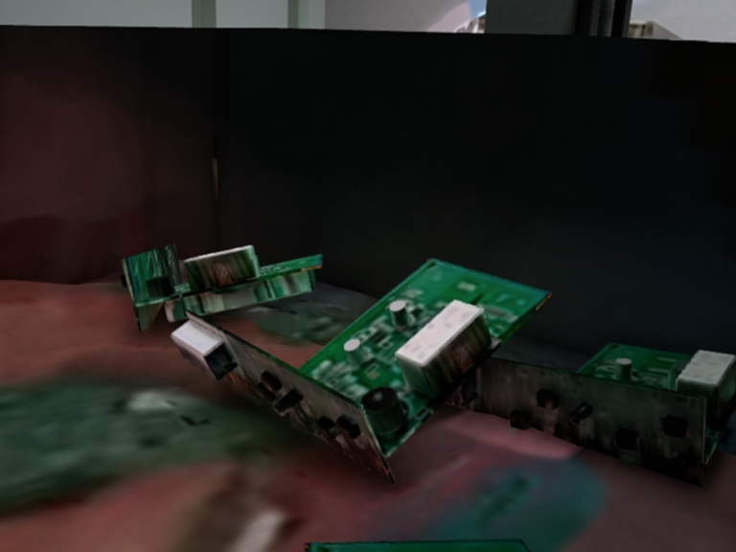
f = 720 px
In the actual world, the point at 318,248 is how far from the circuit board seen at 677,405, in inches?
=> 9.6
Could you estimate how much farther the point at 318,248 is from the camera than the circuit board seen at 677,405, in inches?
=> 8.1
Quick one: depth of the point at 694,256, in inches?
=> 12.3
